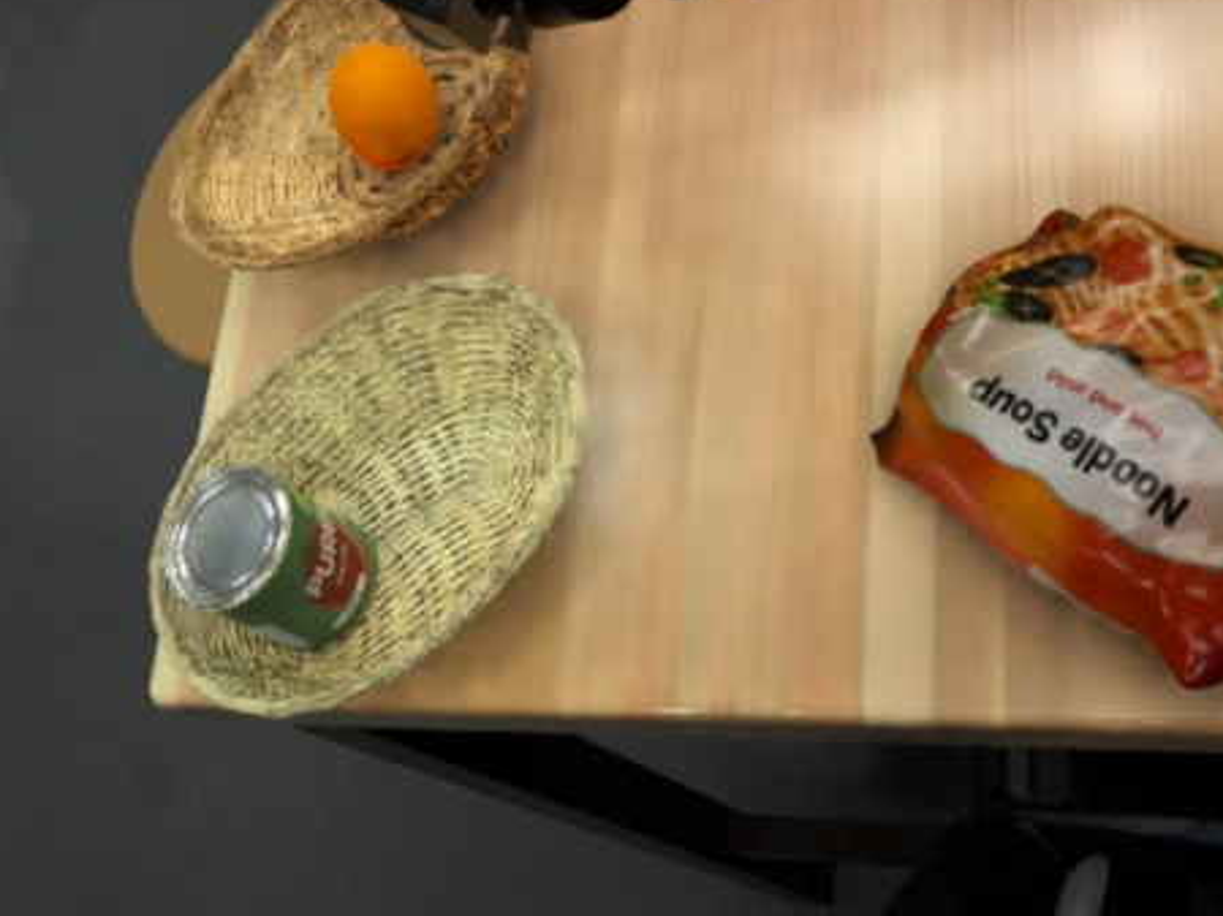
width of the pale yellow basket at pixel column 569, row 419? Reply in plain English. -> I'd estimate 239 millimetres.
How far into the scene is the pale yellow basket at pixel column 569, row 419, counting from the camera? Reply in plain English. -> Close to 676 millimetres.
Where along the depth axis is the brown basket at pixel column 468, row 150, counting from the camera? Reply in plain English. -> It's 721 millimetres away.
